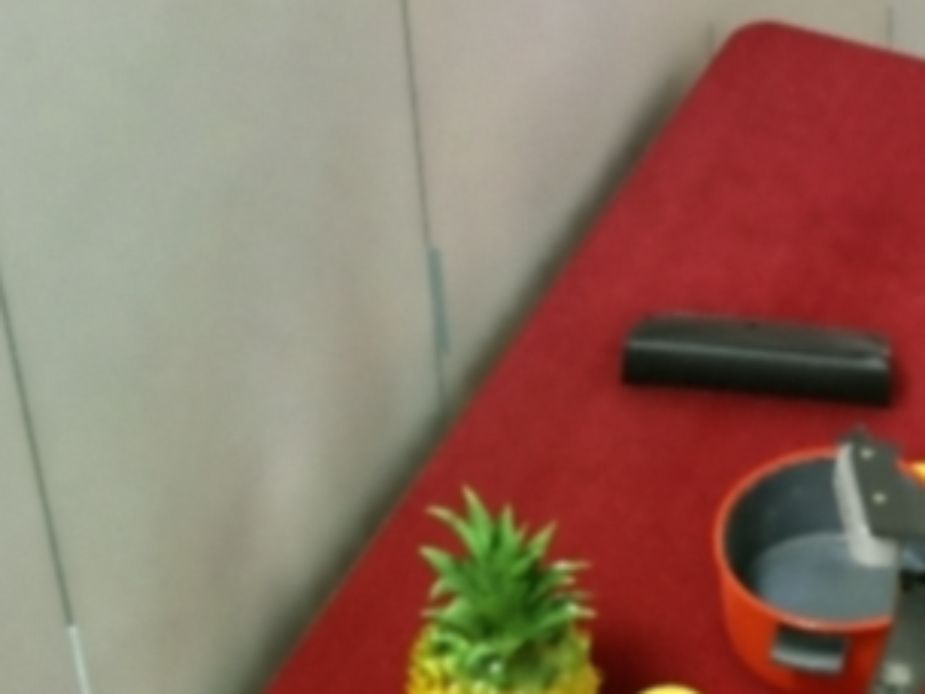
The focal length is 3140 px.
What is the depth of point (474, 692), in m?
1.70
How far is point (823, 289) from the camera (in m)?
2.10
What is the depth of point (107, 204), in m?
1.58
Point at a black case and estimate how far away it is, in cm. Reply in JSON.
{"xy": [832, 368], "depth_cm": 199.6}
